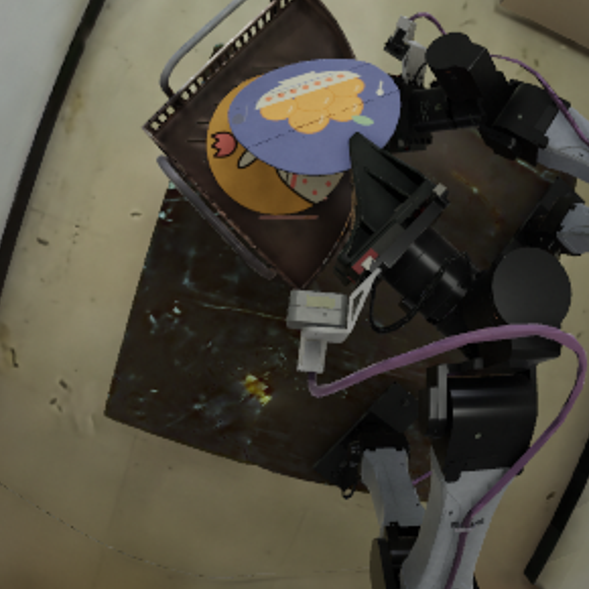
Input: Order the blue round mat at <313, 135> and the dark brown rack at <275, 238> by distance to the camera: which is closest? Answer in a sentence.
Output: The blue round mat is closer to the camera.
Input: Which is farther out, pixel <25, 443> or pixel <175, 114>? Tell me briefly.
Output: Probably pixel <25, 443>.
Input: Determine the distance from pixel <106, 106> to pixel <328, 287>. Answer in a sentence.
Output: I get 1.088 m.
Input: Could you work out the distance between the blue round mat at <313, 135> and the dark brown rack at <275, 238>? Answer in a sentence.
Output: It's about 0.158 m.
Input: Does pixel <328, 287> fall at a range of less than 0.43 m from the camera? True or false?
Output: False.
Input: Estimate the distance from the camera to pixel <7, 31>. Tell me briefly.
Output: About 1.085 m from the camera.
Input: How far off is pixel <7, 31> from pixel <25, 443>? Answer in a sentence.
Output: The distance is about 1.360 m.
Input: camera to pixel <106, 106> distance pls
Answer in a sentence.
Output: That's 1.534 m.
